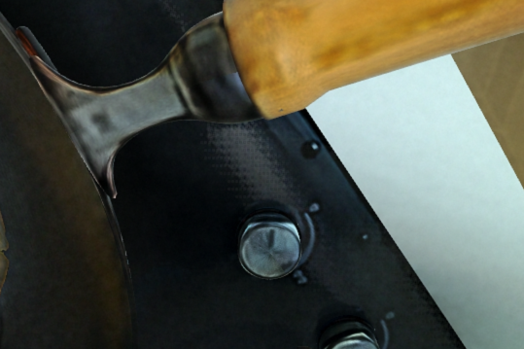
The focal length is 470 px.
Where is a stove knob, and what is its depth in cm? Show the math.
Location: (267, 249)
Edges: (269, 212), (269, 278)
Span in pixels = 278 - 212 = 66 px
Physical span ≈ 4.3 cm
Distance = focal length × physical span / span in pixels = 470 × 4.3 / 66 = 30.6 cm
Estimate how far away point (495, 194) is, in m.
0.306
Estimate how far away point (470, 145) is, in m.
0.296
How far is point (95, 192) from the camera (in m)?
0.174
